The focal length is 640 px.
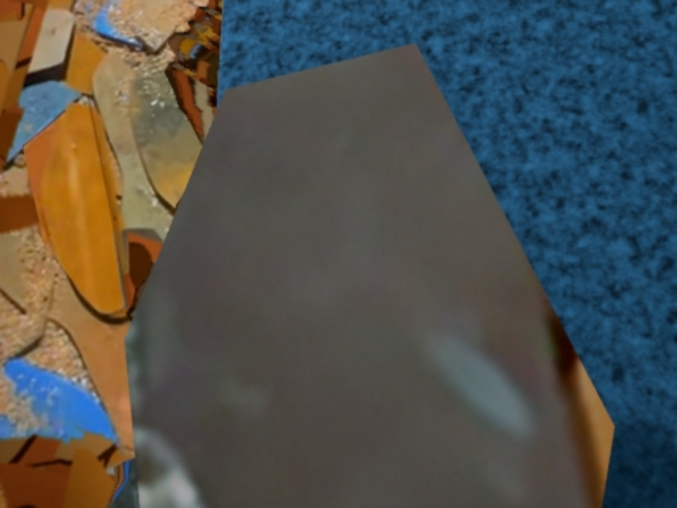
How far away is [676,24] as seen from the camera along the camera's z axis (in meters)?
0.16

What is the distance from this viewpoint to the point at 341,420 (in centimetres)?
9.8

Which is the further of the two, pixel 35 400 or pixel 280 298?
pixel 35 400

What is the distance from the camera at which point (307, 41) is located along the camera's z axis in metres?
0.17

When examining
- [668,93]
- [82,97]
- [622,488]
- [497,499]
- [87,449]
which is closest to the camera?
[497,499]

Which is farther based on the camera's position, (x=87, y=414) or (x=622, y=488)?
(x=87, y=414)

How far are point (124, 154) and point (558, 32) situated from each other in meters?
0.41

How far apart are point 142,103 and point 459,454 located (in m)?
0.48

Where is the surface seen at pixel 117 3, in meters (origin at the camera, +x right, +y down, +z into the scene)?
(-0.186, -0.211, 0.536)

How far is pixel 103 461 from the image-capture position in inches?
17.85

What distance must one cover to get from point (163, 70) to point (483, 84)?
41.4 centimetres

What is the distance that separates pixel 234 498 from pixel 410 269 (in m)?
0.04

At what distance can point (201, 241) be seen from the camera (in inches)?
4.18

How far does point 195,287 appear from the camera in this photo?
0.10m

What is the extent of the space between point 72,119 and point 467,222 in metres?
0.48

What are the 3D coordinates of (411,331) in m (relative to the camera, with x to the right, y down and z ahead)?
(0.012, 0.012, 0.101)

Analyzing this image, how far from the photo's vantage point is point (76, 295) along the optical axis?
489mm

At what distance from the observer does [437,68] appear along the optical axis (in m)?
0.16

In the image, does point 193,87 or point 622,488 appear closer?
point 622,488

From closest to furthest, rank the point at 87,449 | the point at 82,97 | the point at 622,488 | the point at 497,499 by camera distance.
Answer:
1. the point at 497,499
2. the point at 622,488
3. the point at 87,449
4. the point at 82,97

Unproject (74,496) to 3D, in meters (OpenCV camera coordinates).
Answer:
(-0.185, 0.170, 0.448)

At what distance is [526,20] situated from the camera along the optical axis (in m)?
0.16

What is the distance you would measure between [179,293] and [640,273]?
0.10m
